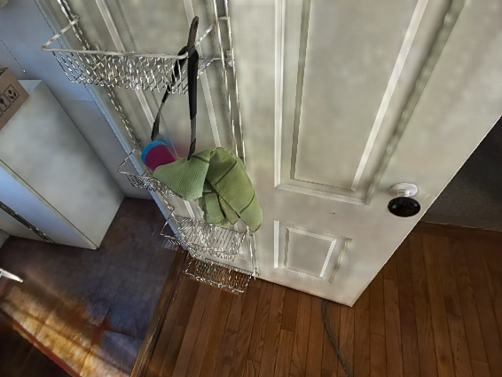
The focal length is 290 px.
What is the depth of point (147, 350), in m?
1.27
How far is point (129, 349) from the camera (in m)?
1.29
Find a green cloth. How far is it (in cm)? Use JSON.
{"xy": [222, 213], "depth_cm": 65.7}
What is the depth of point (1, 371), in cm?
132.4
